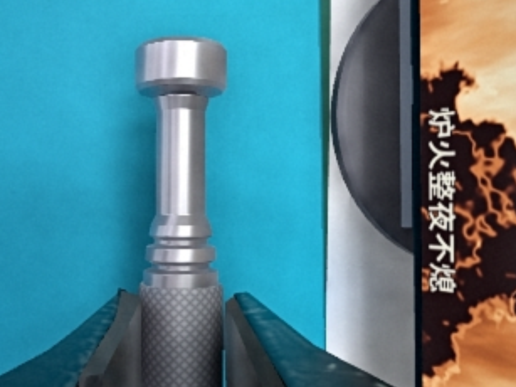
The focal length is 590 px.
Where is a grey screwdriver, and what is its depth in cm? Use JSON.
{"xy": [170, 310], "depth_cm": 10.3}
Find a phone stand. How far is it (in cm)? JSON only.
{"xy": [384, 175], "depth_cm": 13.9}
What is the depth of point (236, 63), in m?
0.139
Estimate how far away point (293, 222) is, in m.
0.142
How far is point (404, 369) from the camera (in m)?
0.148
